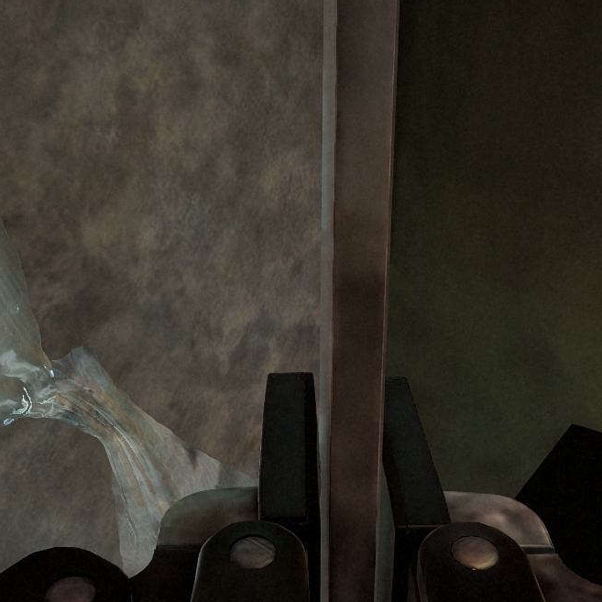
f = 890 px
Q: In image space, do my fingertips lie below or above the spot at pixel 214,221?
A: below
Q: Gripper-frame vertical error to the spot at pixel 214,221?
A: 3.3 centimeters down
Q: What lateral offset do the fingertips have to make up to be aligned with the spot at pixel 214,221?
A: 3.3 centimeters left
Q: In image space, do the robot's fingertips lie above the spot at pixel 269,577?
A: yes
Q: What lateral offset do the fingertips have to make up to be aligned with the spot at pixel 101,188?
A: 6.6 centimeters left
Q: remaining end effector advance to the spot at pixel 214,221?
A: 19.5 centimeters
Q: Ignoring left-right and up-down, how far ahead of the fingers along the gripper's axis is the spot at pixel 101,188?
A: 15.7 centimeters
